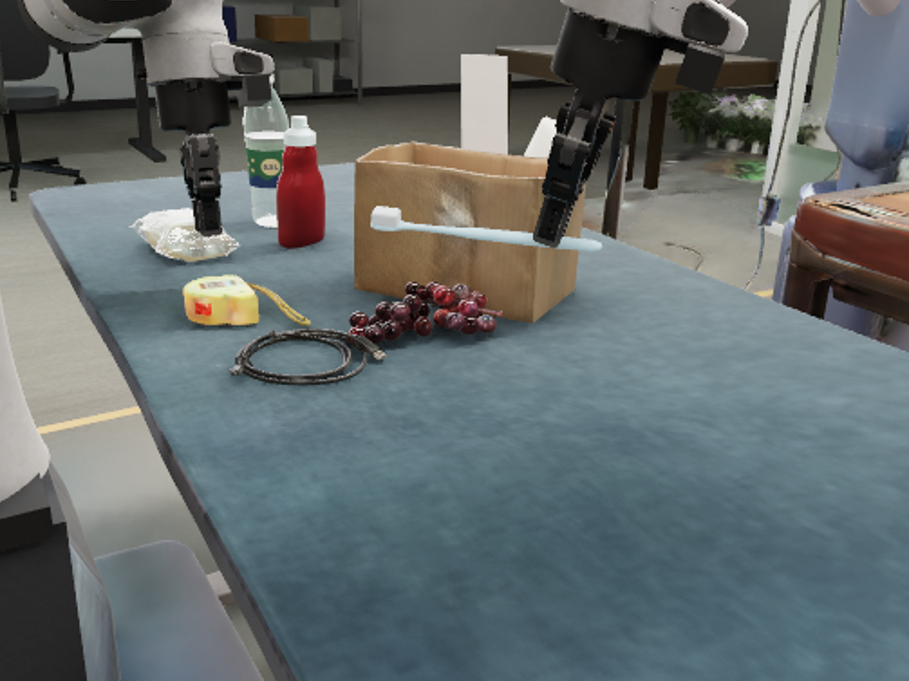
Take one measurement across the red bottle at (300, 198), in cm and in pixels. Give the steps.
True size ≈ 13.5 cm
Edge pixels: (300, 146), (300, 247)
Size in the image = 247 - 146 = 101 px
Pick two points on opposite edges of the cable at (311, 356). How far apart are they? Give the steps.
True size ≈ 14.1 cm
Edge pixels: (236, 356), (386, 356)
Size in the image = 386 - 236 = 150 px
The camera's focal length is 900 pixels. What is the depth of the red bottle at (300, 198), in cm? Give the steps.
Depth = focal length × true size / size in the image = 900 × 13.5 / 101 = 120.3 cm
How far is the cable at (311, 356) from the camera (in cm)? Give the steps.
Depth = focal length × true size / size in the image = 900 × 14.1 / 150 = 84.6 cm
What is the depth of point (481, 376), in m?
0.848
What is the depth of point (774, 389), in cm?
84.1
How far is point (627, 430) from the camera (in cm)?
75.6
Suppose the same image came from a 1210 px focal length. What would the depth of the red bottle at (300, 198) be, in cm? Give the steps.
Depth = focal length × true size / size in the image = 1210 × 13.5 / 101 = 161.7 cm
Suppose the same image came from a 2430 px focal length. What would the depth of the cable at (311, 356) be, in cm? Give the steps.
Depth = focal length × true size / size in the image = 2430 × 14.1 / 150 = 228.4 cm
